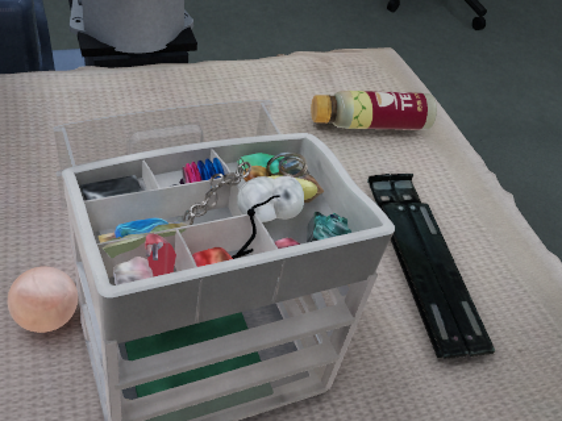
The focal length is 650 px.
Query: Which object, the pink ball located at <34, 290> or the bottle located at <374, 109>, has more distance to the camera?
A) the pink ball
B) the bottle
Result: B
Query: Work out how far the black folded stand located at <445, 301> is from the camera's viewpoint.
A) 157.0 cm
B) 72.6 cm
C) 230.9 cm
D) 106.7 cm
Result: B
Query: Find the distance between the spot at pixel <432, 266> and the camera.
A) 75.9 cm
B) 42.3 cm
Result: A
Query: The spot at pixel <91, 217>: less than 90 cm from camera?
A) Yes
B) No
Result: A
